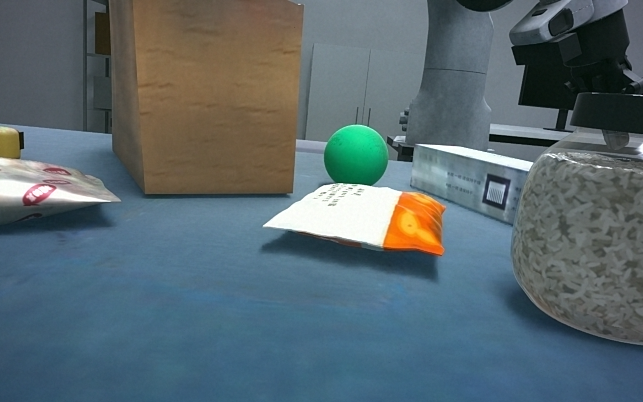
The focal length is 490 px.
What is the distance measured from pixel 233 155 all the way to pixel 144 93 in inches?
3.14

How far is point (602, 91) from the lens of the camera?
0.612 metres

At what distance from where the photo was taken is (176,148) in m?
0.374

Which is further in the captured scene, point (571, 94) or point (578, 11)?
point (571, 94)

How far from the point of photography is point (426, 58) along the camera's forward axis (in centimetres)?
87.0

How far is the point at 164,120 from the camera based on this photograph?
36.6cm

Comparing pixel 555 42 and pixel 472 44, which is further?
pixel 472 44

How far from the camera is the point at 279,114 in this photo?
1.310 feet

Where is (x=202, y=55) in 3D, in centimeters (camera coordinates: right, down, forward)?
(-8.7, -10.7, 36.2)

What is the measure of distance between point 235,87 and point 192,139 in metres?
0.052

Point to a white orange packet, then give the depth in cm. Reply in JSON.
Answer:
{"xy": [371, 210], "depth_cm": 29.7}

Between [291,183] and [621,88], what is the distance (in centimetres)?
44.9

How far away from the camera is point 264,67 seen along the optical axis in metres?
0.382

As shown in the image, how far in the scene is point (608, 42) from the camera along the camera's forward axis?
0.576 m

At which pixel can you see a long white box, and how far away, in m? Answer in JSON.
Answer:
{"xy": [454, 168], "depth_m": 0.468}

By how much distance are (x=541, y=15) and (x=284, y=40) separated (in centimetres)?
35.7

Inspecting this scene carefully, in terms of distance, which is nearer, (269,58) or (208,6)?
(208,6)

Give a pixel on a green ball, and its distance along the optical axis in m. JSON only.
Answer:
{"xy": [352, 154], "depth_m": 0.451}

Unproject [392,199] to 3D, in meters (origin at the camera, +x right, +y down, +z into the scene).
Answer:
(0.047, -0.001, 0.327)

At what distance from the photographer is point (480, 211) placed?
1.424 feet
